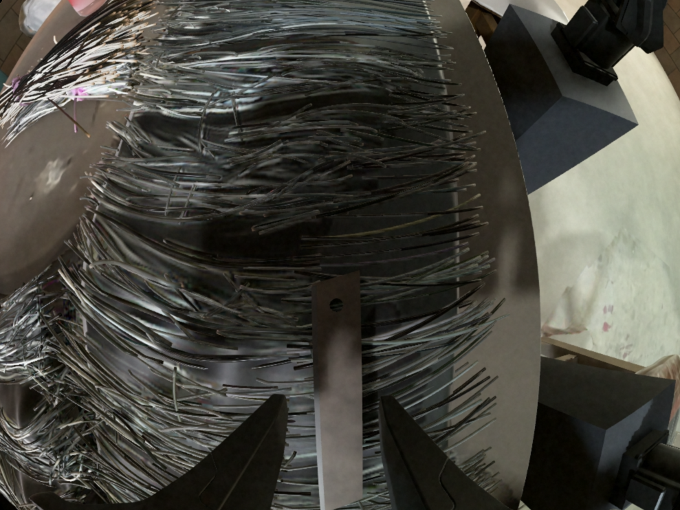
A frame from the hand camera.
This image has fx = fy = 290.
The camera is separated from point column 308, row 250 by 13.1cm.
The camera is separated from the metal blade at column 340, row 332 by 10.6cm.
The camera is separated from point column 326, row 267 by 13.1cm.
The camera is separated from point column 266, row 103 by 13.9cm.
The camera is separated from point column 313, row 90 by 13.6cm.
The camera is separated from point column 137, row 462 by 11.0cm.
